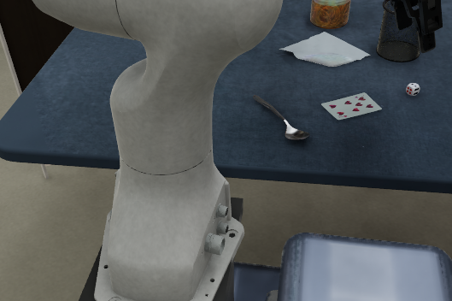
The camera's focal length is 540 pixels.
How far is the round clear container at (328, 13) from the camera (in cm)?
112.3
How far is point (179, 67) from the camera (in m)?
0.486
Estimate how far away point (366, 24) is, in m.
1.155
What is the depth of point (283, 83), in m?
1.004
